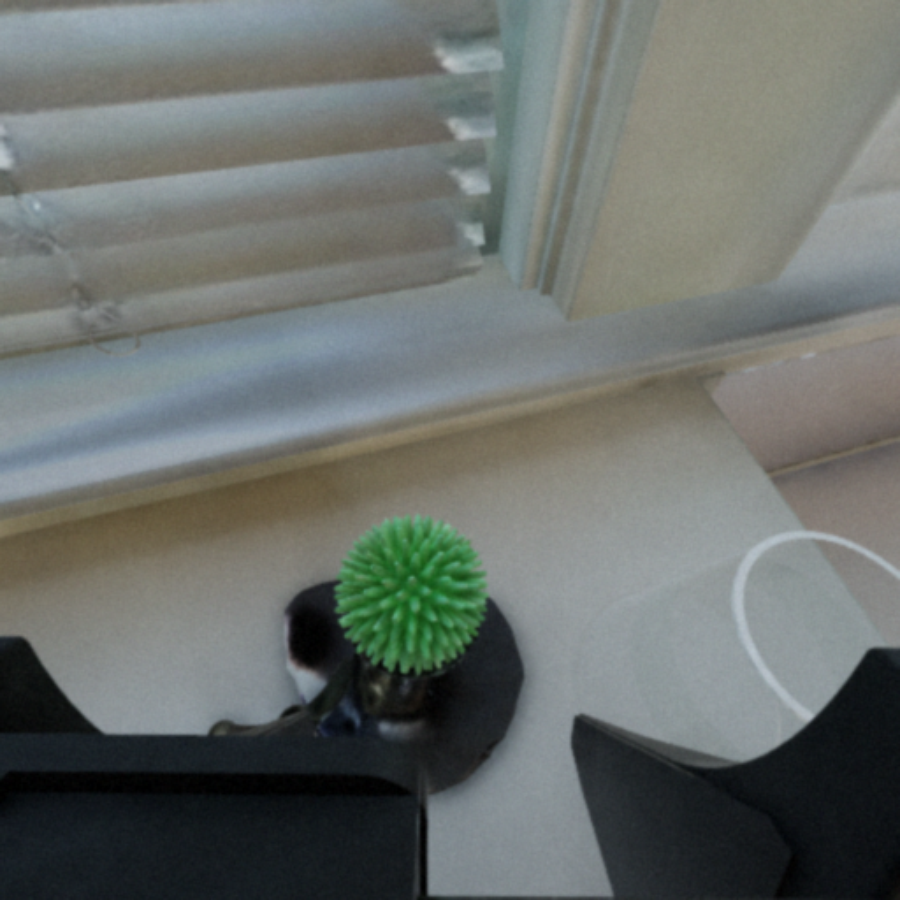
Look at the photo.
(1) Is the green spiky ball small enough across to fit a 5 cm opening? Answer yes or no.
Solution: yes
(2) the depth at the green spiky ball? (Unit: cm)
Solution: 12.6 cm
